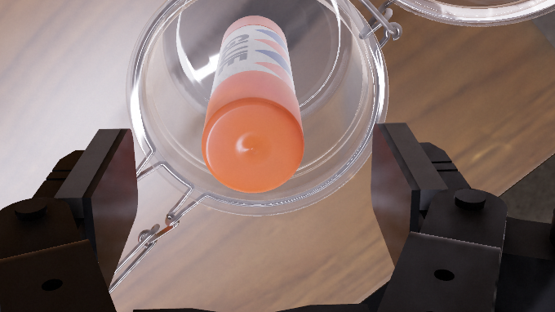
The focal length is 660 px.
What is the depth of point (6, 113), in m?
0.279
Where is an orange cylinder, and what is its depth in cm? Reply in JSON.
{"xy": [255, 141], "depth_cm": 16.8}
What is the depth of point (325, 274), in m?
0.308
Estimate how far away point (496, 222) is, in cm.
10.3
